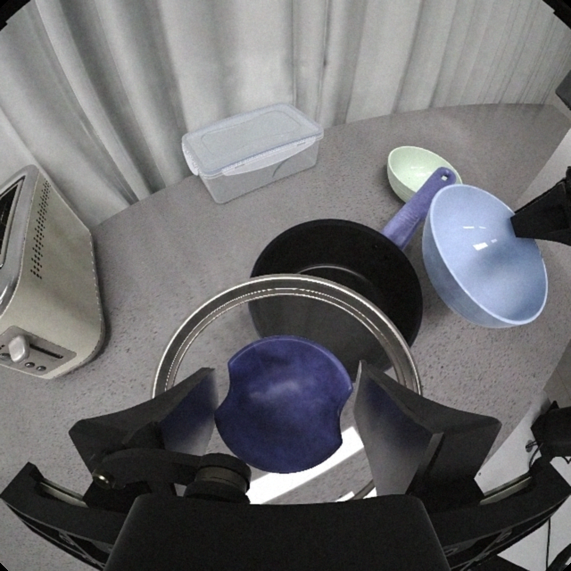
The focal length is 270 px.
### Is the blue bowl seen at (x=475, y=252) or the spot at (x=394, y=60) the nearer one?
the blue bowl seen at (x=475, y=252)

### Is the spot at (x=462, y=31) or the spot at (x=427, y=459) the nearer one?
the spot at (x=427, y=459)

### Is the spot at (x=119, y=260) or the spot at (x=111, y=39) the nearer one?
the spot at (x=111, y=39)

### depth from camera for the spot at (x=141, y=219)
40.3 centimetres

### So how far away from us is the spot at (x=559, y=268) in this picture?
35.6 centimetres

